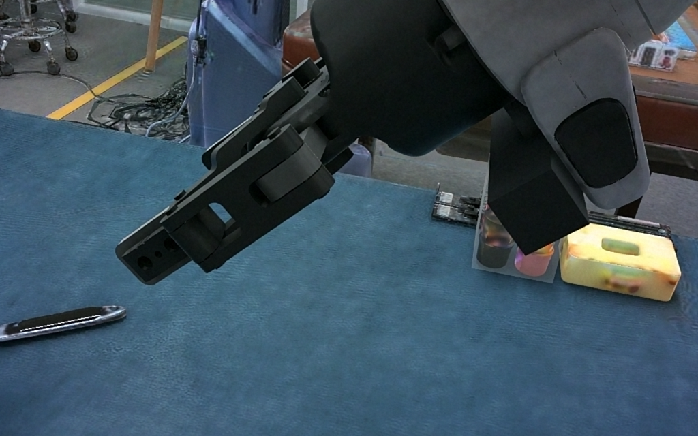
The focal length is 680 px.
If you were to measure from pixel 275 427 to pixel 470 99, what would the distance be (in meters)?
0.343

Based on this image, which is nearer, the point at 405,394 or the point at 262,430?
the point at 262,430

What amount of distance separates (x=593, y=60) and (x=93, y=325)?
0.484m

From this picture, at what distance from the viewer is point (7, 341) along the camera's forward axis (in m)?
0.550

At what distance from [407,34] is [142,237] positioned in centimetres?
13.0

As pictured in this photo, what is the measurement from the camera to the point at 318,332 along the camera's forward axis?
0.595m

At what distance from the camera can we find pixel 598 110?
225mm

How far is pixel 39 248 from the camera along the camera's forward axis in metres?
0.657

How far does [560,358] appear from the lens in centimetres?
59.6

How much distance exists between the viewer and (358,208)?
0.779m

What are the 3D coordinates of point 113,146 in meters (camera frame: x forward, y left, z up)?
(0.847, 0.292, 0.088)

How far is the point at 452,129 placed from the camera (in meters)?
0.250

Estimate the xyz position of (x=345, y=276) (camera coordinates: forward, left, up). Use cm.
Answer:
(66.7, 0.4, -5.7)

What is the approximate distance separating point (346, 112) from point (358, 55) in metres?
0.020

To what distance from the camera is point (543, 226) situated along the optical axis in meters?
0.238

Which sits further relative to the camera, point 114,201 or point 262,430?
point 114,201

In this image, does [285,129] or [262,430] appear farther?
[262,430]
